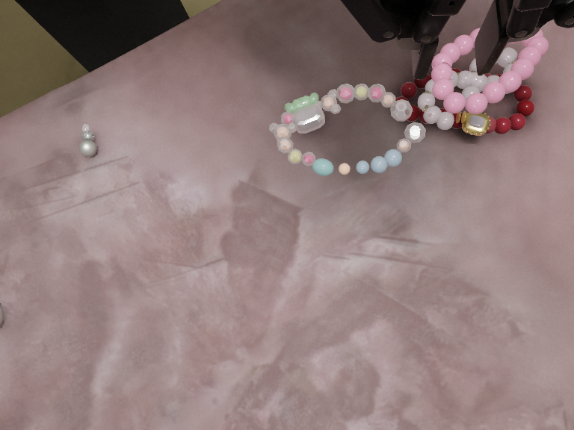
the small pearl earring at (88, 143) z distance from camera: 32 cm
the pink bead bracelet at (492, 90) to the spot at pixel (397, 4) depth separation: 6 cm
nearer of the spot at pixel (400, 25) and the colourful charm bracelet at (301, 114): The spot at pixel (400, 25)
